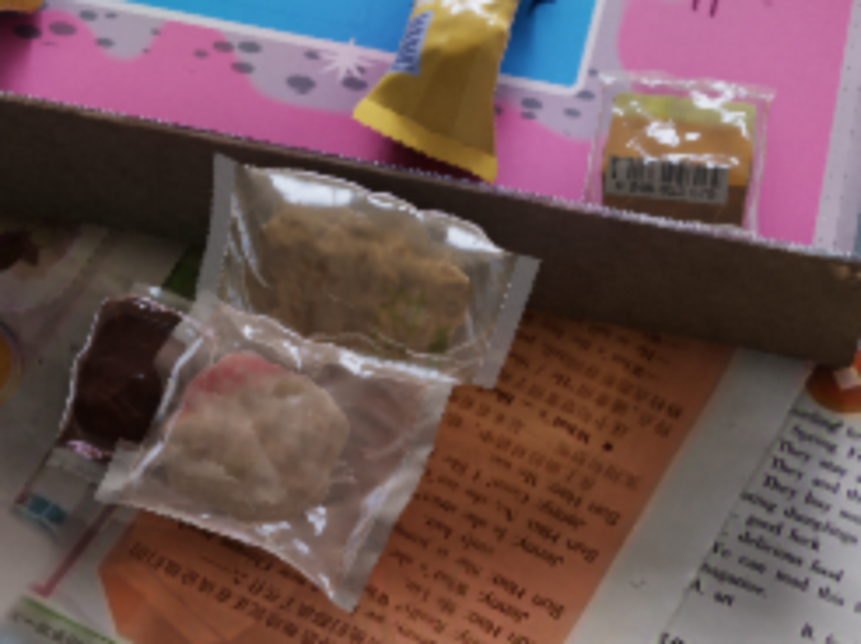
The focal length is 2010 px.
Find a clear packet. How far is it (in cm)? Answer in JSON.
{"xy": [313, 432], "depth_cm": 42.0}
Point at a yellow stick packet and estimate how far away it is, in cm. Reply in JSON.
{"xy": [439, 89], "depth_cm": 47.6}
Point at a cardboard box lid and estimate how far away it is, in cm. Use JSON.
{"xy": [113, 148], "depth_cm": 45.3}
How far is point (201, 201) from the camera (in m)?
0.465
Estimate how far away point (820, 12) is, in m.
0.517
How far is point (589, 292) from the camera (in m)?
0.468
